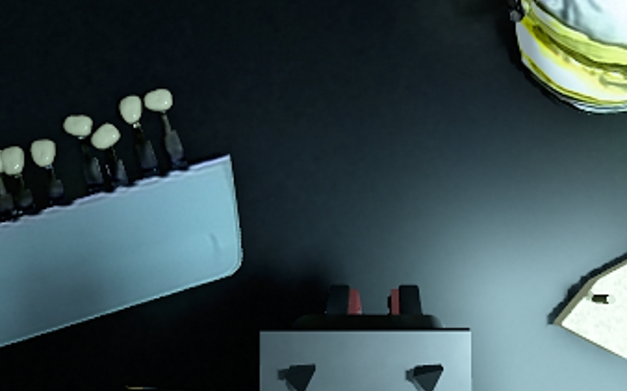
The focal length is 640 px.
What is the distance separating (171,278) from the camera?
0.770 ft

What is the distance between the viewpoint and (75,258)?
0.24 m

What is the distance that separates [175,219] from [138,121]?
1.64 inches

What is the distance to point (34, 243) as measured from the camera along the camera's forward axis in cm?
24.2

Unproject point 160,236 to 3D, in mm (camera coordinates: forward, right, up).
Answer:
(237, -53, -14)

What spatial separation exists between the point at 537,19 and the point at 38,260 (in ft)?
0.64

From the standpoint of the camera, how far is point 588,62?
0.20m

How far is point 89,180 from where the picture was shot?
0.809 ft

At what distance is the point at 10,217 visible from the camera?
248 millimetres

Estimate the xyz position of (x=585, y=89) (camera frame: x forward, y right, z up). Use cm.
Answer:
(21.4, 9.5, 3.7)

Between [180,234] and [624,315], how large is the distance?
15.6 centimetres

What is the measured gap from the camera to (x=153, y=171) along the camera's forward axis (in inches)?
9.64

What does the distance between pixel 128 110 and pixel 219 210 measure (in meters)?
0.05

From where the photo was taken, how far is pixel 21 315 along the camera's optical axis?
0.24 m
